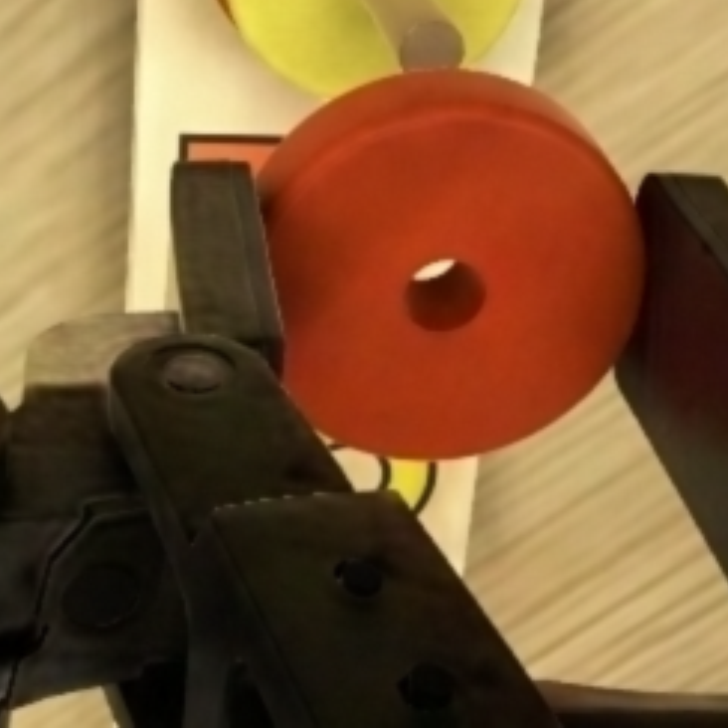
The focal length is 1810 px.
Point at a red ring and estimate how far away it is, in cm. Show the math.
Position in the image: (532, 183)
Endpoints: (427, 68), (485, 453)
Apparent size = √((485 − 427)² + (453 − 68)²) = 389 px
Real size ≈ 3.7 cm
Distance = focal length × real size ÷ apparent size = 1810 × 3.7 ÷ 389 = 17.2 cm
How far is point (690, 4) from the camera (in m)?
0.254
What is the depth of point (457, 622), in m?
0.092
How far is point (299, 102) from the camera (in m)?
0.246
